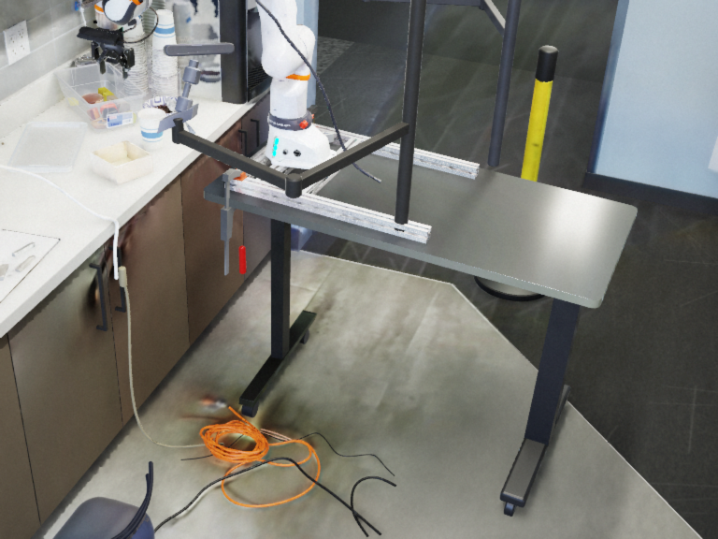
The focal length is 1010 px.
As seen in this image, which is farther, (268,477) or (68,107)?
(68,107)

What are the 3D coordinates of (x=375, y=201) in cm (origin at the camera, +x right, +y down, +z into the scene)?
(4.9, -20.3, 302.0)

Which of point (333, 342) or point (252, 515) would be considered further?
point (333, 342)

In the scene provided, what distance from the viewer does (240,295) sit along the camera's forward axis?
4.068 m

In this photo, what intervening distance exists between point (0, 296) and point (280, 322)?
3.896ft

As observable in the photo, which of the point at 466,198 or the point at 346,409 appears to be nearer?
the point at 466,198

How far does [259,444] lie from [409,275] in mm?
1214

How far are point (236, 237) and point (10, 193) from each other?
39.92 inches

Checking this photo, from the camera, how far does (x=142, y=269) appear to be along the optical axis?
3.107m

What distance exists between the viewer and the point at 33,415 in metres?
2.686

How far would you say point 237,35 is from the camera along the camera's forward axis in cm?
340.5

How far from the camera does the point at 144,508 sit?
9.172ft

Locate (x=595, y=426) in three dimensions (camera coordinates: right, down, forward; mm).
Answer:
(817, 542, 3491)

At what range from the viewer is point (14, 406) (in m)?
2.592

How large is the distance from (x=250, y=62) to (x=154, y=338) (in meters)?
1.095

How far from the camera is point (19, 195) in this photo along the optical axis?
292.3 cm

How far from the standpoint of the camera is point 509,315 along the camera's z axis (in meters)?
4.033
